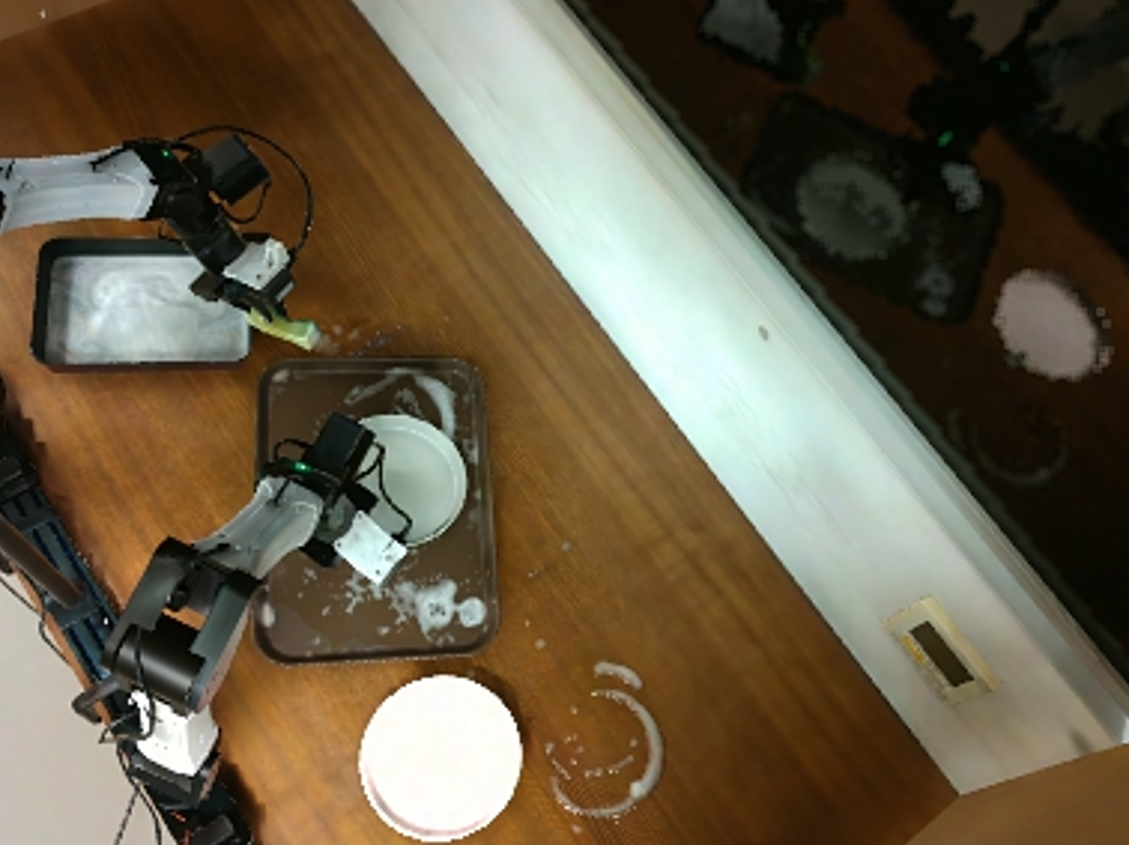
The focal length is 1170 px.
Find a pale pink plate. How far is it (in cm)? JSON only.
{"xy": [434, 768], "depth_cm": 138.1}
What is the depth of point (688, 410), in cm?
157.7
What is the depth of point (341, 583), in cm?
145.4
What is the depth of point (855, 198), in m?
1.137
